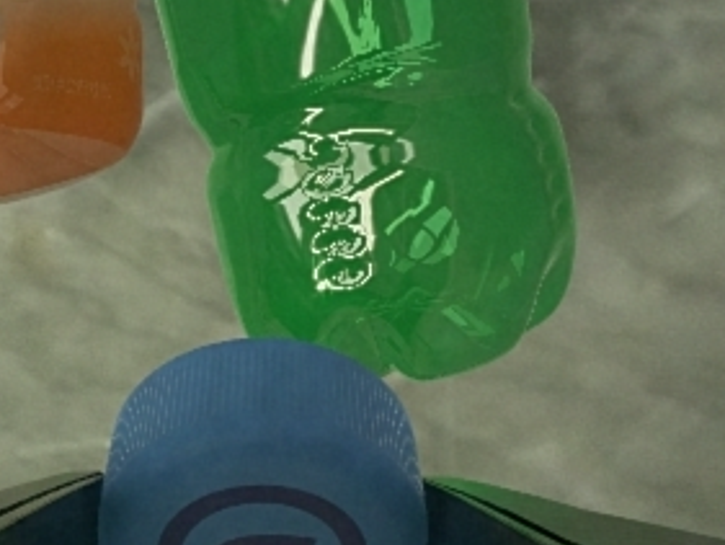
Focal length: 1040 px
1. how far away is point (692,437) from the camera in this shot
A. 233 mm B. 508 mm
A. 233 mm
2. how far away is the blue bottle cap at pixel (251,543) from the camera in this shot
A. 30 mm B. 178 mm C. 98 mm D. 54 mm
C. 98 mm
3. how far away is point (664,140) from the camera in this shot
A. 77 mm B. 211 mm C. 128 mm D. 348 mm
B. 211 mm
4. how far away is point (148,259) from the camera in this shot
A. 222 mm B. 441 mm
A. 222 mm
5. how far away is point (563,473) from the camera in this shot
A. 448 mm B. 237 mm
B. 237 mm
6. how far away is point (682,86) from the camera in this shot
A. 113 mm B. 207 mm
B. 207 mm
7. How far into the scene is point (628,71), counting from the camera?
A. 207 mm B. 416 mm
A. 207 mm
